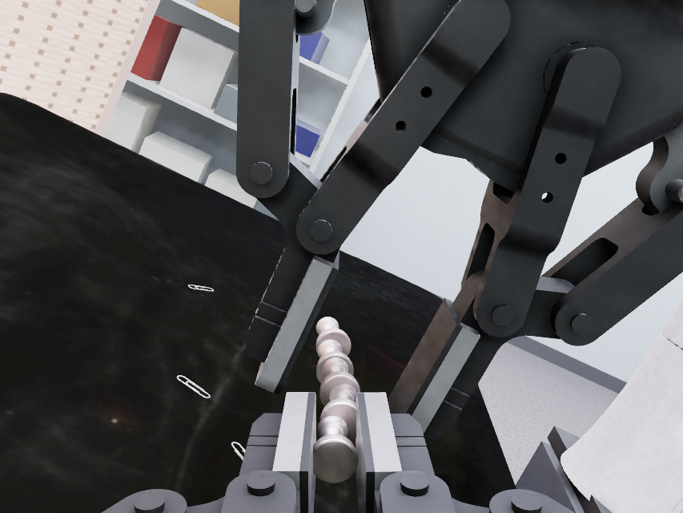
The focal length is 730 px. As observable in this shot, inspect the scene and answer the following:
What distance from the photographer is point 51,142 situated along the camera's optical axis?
0.881 meters

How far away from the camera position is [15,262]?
20.86 inches

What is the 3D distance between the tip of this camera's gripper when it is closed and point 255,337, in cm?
3.5

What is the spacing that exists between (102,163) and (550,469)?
24.52 inches

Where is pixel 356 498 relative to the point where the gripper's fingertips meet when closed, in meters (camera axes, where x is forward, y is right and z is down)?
(0.277, 0.010, 0.105)

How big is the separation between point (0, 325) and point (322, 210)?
1.125 ft

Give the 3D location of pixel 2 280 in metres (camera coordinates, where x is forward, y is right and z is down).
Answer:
(0.494, -0.233, 0.017)

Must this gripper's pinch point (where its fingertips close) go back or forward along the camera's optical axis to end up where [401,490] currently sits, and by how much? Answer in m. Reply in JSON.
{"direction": "back", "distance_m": 0.039}

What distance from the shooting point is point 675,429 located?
56.0cm

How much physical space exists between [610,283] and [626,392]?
483mm

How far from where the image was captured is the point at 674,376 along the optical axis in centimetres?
57.0

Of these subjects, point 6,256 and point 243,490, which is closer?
point 243,490

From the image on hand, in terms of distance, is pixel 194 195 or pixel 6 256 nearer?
pixel 6 256

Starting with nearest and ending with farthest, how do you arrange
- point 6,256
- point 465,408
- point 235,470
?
1. point 235,470
2. point 6,256
3. point 465,408

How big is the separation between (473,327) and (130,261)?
1.652 ft

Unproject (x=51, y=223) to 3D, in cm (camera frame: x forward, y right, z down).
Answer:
(63.4, -25.5, -2.9)

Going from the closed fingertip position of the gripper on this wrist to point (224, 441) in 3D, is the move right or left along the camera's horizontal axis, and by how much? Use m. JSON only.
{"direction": "left", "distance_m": 0.069}

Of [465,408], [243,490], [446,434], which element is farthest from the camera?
[465,408]

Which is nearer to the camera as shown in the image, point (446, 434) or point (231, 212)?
point (446, 434)

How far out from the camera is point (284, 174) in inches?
6.58

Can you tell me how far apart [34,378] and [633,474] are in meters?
0.445

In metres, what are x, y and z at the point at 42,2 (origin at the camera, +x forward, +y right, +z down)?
(1.302, -0.539, -0.459)

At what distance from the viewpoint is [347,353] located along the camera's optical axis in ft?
0.711

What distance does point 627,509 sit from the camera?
1.853ft

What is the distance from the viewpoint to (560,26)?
0.160 metres

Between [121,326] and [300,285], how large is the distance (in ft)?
1.209

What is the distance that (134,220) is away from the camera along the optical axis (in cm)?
74.7
